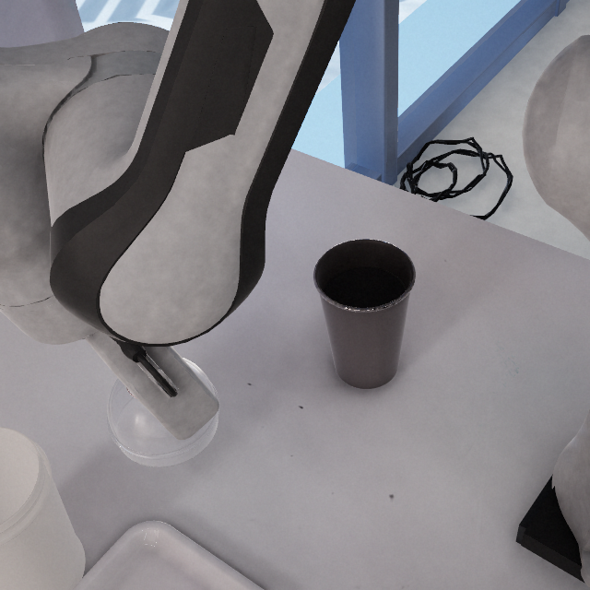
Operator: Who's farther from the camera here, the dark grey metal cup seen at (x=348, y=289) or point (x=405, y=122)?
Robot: Point (x=405, y=122) is the farther one.
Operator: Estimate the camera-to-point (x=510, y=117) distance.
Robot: Point (x=510, y=117) sits about 239.4 cm away.
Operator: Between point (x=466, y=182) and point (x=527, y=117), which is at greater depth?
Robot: Point (x=466, y=182) is deeper.
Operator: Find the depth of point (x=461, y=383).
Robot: It's about 84.6 cm away.
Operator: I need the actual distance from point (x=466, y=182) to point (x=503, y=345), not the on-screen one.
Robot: About 140.3 cm, straight-line.
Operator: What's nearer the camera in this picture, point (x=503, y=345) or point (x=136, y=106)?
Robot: It looks like point (x=136, y=106) is nearer.
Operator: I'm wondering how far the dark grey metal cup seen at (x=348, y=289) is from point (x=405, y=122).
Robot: Roughly 158.5 cm in a straight line.
